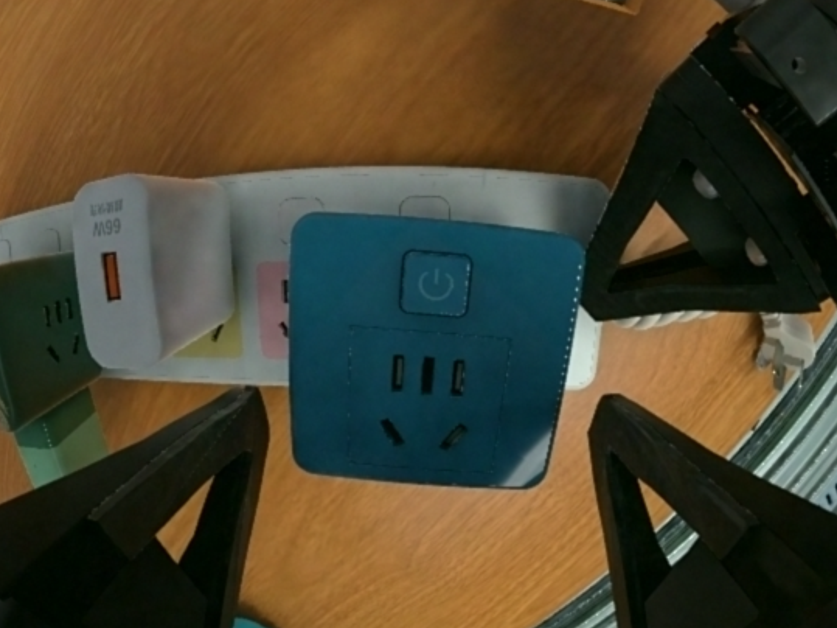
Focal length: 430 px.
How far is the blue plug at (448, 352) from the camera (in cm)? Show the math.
True size ≈ 6.0 cm
Endpoints: (287, 340), (569, 362)
Apparent size = √((569 - 287)² + (362 - 340)²) = 283 px
Distance = focal length × true size / apparent size = 430 × 6.0 / 283 = 9.1 cm
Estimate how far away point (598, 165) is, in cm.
16.0
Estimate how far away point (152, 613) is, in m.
0.051
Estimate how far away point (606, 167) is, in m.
0.160
